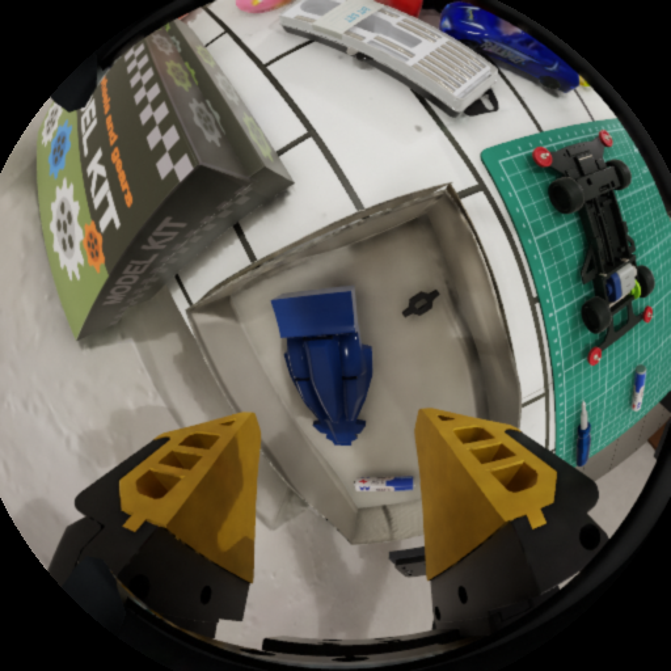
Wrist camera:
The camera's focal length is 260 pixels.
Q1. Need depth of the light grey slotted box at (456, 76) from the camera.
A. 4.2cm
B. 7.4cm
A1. B

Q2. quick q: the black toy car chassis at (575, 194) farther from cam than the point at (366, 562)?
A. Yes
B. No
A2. B

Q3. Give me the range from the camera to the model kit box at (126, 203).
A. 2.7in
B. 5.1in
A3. A

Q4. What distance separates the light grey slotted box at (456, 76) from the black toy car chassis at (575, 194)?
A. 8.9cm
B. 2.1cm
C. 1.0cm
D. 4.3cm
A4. A

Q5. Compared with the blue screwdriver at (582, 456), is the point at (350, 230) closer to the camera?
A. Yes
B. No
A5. A

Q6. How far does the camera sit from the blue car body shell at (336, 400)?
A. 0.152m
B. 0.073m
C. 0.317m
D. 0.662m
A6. A

